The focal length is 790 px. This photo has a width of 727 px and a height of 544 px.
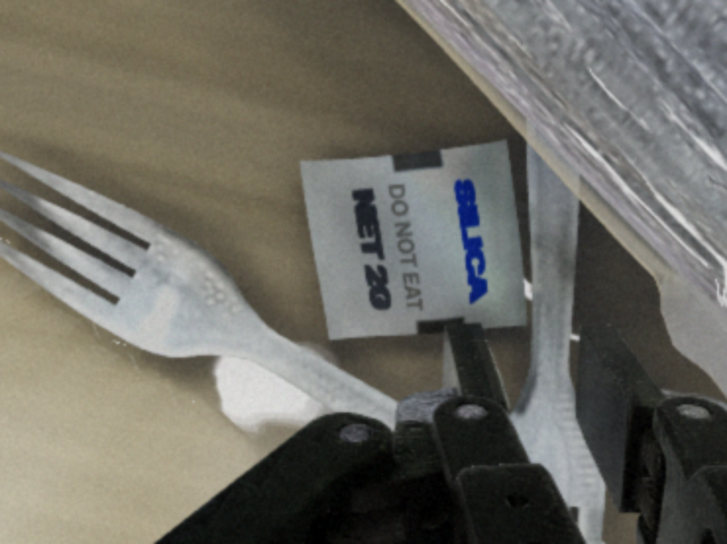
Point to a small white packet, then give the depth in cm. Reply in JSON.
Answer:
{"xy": [458, 230], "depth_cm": 16.6}

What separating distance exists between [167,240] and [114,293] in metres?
0.02

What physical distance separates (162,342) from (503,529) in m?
0.10

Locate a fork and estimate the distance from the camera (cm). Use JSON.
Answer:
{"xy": [207, 307], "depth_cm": 17.1}

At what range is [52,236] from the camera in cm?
17.1

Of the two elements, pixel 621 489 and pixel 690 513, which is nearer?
pixel 690 513

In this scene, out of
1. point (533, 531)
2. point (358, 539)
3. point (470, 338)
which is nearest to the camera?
point (533, 531)

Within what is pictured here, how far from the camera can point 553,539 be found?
8.4 centimetres

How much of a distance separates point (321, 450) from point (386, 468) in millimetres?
10

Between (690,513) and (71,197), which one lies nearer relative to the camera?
(690,513)

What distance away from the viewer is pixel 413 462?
4.64 inches

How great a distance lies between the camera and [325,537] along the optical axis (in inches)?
4.65

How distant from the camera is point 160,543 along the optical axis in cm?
9.2

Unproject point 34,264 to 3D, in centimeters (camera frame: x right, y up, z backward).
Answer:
(-7.0, 0.1, -17.1)

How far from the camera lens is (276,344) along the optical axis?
6.72 inches

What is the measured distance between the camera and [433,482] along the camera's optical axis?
11.6cm

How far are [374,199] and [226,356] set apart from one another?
47 millimetres

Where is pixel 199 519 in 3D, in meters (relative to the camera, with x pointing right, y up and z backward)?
(-0.020, -0.031, -0.096)

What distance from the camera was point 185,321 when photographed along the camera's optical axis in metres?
0.17
